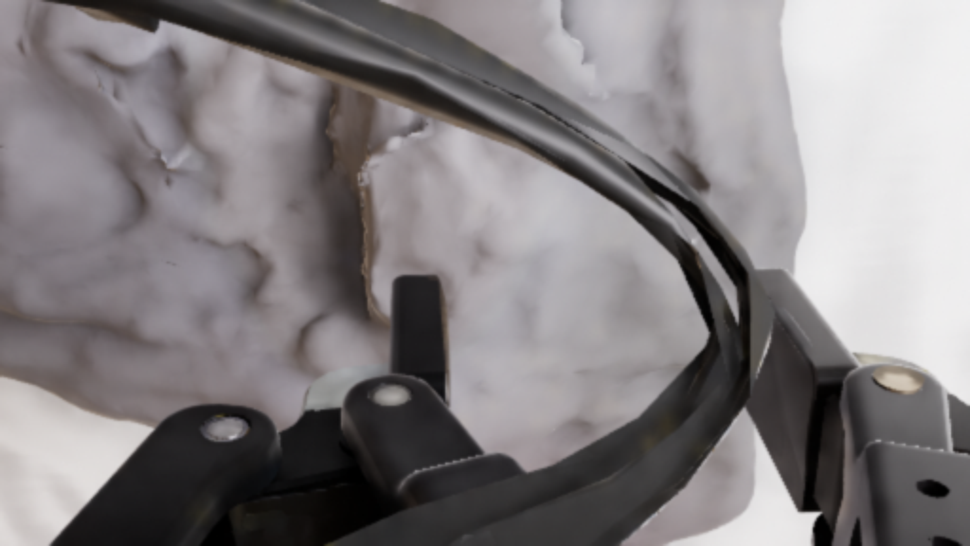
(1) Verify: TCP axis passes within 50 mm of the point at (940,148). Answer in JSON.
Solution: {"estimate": false}
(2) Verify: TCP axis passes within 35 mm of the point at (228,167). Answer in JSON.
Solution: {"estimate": false}
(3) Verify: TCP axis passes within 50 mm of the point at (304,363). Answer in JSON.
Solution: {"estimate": false}
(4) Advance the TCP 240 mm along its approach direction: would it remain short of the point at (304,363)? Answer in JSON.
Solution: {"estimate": false}
